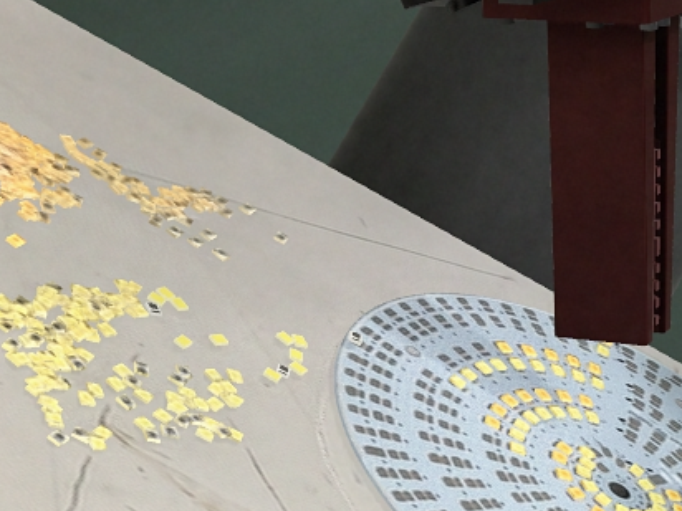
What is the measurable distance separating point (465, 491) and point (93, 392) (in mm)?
83

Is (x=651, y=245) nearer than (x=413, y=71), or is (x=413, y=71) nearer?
(x=651, y=245)

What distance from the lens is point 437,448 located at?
0.490 m

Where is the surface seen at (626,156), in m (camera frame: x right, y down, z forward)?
(0.062, -0.022, 0.500)

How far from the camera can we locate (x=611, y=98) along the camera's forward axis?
1.633ft

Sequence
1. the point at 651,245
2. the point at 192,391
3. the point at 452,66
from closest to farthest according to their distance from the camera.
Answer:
the point at 192,391 < the point at 651,245 < the point at 452,66

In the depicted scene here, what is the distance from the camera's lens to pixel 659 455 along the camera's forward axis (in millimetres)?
533

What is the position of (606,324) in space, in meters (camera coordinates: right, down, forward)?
(0.059, 0.016, 0.513)

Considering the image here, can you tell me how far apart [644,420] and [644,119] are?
84 mm

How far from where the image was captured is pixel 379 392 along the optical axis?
1.635 ft

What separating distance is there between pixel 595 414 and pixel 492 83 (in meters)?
0.408

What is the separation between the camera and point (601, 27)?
1.584 ft

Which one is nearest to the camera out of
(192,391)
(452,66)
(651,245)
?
(192,391)

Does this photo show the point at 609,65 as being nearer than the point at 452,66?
Yes

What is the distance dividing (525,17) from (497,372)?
91mm

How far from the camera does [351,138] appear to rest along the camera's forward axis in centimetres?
100.0

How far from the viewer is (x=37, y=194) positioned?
504 mm

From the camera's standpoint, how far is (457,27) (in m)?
0.942

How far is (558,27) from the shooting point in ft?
1.638

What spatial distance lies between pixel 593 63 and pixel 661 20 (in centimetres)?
2.1

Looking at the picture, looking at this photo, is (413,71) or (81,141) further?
(413,71)

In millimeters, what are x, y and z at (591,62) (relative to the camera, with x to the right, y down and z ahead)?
(54, -42, 498)

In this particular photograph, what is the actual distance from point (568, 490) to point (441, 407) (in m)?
0.033
